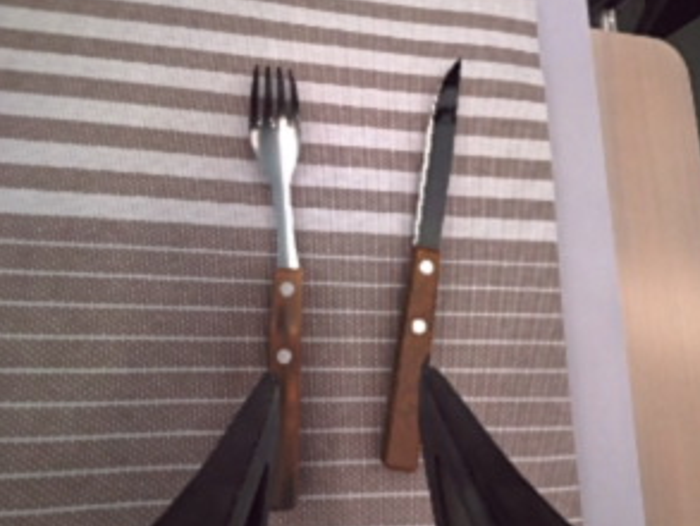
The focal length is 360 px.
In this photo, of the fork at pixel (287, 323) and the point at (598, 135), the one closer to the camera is the fork at pixel (287, 323).
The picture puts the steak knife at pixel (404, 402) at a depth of 165 millimetres.
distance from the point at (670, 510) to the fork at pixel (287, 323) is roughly 239 millimetres
